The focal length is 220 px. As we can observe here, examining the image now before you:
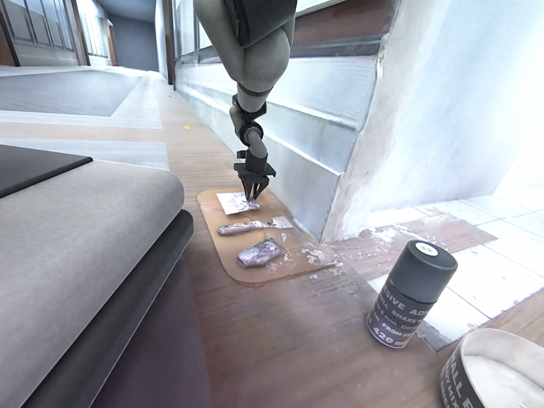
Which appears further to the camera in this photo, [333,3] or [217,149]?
[217,149]

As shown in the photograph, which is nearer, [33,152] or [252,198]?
[33,152]

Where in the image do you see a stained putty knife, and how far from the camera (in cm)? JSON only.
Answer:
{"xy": [242, 228], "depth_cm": 54.3}

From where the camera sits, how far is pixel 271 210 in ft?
2.19

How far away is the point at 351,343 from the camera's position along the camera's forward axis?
34.5 centimetres

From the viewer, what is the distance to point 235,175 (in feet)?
2.88

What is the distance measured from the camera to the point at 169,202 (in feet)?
1.09

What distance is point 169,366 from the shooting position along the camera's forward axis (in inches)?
11.29

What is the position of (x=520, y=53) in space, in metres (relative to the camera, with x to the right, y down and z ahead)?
(0.743, -0.449, 0.673)

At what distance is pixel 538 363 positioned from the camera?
302 millimetres

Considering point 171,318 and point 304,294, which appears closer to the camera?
point 171,318

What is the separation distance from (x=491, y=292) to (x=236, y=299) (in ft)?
1.80

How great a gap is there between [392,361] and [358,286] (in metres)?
0.14

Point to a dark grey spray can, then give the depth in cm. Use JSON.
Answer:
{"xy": [391, 308], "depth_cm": 32.1}

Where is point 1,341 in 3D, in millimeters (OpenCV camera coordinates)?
(-166, 84, 138)

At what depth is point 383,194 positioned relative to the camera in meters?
0.73

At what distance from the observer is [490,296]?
0.48 metres

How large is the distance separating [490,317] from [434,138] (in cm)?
50.8

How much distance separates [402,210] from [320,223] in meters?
0.43
